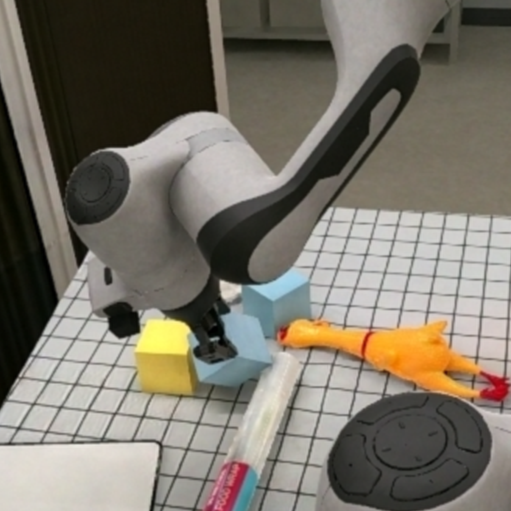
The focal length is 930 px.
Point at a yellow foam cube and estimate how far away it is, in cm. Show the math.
Location: (170, 345)
Opposite edges: (165, 320), (165, 394)
Size in pixels = 394 - 320 = 74 px
Actual size ≈ 9.9 cm
Depth = focal length × actual size / size in pixels = 930 × 9.9 / 74 = 124.4 cm
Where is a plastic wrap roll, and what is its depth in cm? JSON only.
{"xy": [236, 488], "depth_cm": 105.2}
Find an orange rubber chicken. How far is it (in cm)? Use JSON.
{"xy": [382, 348], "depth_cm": 124.4}
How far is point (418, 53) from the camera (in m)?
0.812
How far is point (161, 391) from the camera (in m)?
1.251
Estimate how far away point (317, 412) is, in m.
1.212
